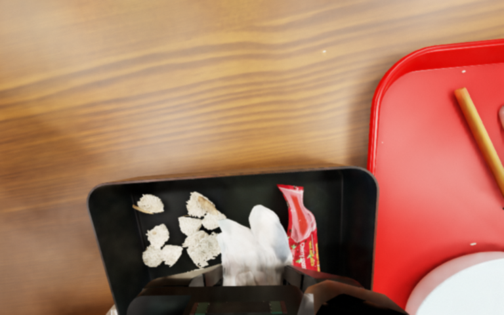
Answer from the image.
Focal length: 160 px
In gripper coordinates, the offset from the fingertips to the light brown wooden chopstick is 9.7 inches to the right, 3.8 inches up and 0.4 inches forward.
In gripper coordinates, the offset from the fingertips to the food scraps is 2.7 inches to the left, 0.4 inches up and 1.6 inches forward.
